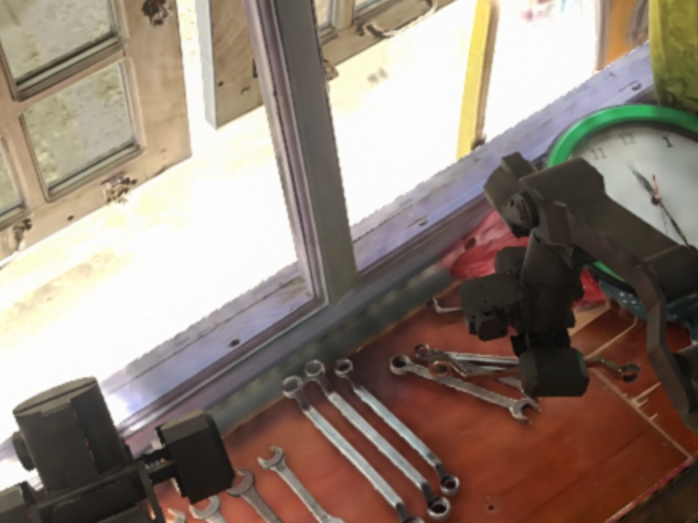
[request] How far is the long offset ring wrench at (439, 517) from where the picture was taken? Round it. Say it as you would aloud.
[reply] One hundred twenty-four centimetres.
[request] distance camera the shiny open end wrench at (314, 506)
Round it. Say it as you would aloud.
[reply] One hundred twenty-seven centimetres.
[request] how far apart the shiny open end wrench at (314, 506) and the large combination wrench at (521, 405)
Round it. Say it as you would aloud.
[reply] Twenty-four centimetres.
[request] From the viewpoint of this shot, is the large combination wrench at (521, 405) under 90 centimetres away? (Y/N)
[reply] N.
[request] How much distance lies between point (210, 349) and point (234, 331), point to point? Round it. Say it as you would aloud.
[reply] Three centimetres.
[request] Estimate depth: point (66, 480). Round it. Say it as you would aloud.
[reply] Seventy-nine centimetres.
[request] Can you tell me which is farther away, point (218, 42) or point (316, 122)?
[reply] Point (218, 42).
